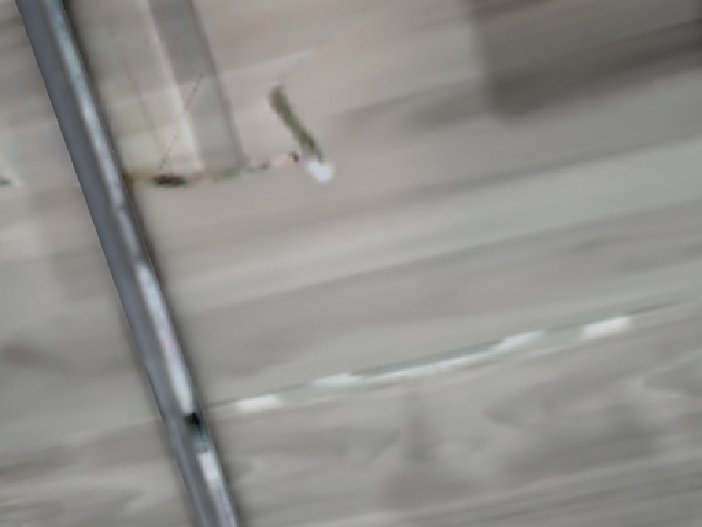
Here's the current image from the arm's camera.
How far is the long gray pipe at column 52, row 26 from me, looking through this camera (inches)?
around 15 inches

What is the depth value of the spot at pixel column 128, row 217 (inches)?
around 16 inches

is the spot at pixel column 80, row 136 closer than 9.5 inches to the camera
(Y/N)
N

